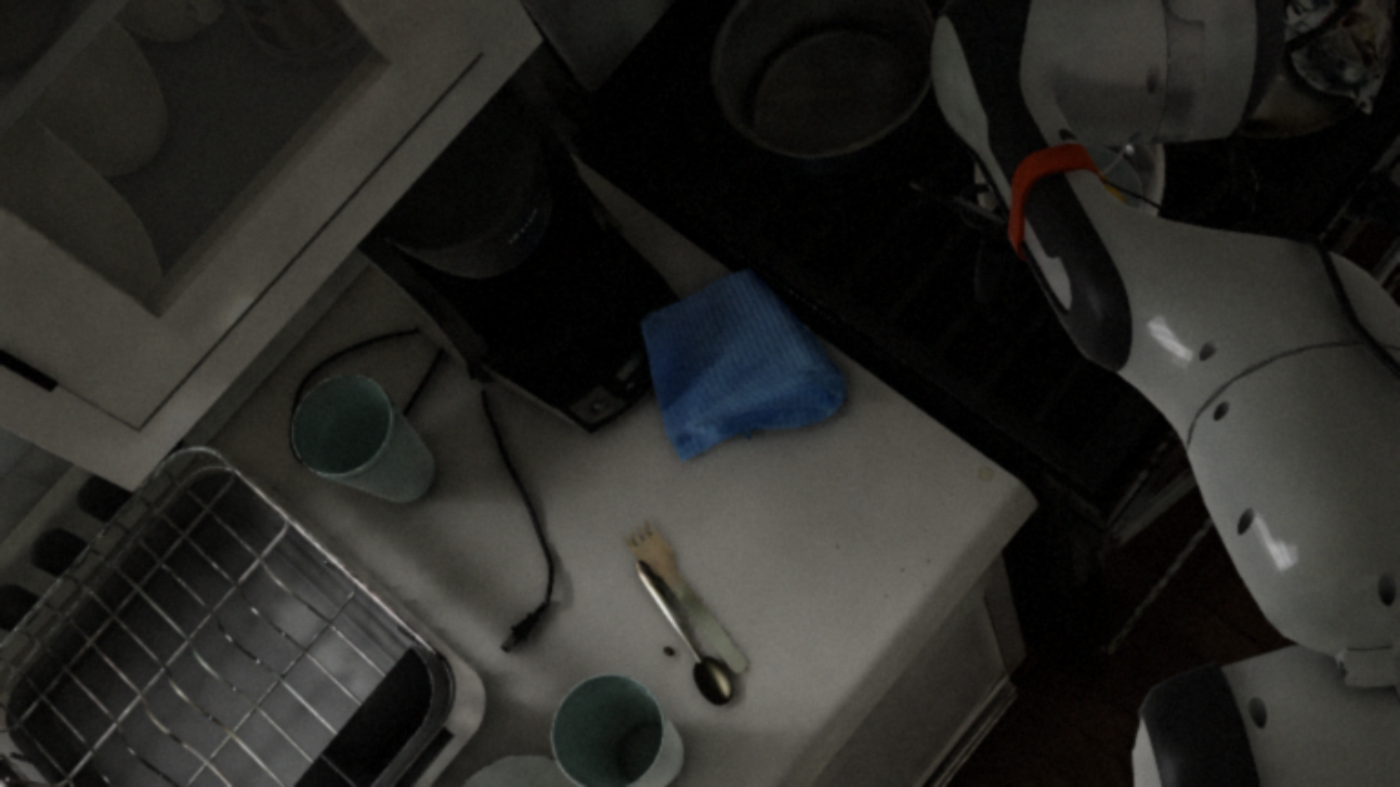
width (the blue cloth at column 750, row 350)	14 centimeters
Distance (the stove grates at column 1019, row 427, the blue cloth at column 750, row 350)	25 centimeters
